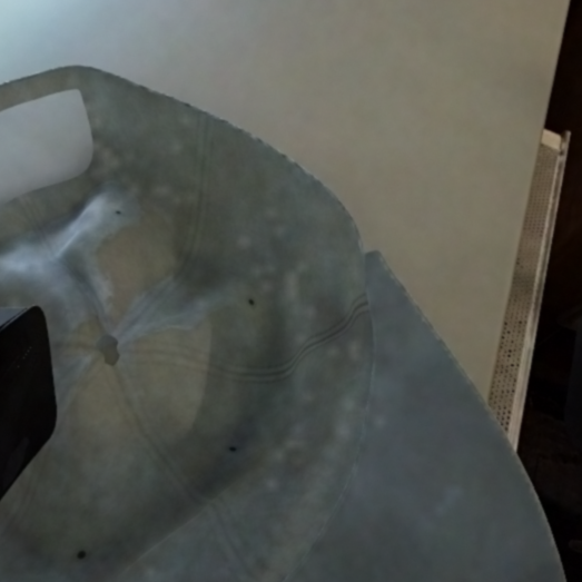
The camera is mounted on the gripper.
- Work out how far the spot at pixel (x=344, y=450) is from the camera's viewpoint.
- 17.1 centimetres
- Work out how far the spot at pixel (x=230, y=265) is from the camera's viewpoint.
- 26.3 centimetres
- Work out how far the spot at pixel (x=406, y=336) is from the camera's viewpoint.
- 17.4 centimetres
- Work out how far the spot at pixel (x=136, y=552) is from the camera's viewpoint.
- 19.6 centimetres
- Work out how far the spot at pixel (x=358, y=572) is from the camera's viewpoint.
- 14.8 centimetres
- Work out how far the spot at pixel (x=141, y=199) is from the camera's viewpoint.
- 26.2 centimetres
